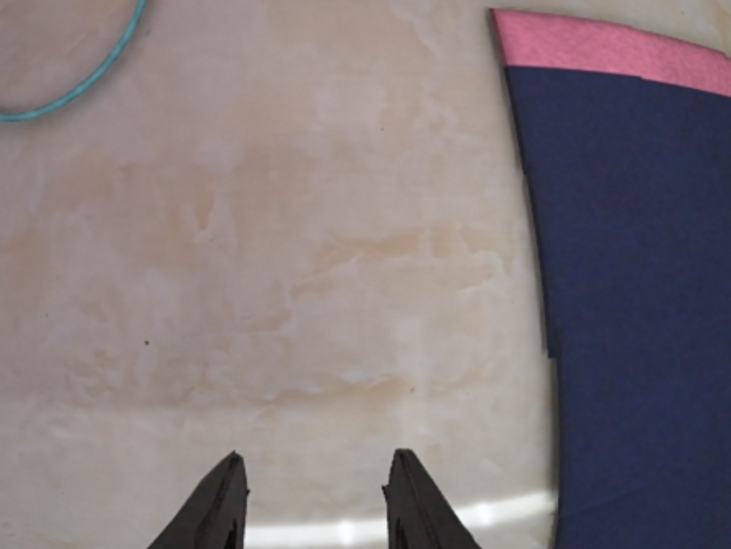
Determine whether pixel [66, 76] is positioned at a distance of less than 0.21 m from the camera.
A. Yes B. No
A
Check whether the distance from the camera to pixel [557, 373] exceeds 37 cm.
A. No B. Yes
A
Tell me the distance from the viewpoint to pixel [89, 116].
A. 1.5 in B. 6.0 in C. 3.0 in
B
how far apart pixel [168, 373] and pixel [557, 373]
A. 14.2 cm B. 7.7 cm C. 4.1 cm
A
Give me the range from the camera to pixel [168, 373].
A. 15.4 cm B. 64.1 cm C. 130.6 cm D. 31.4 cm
A
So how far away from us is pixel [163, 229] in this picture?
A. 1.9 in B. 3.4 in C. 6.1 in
C
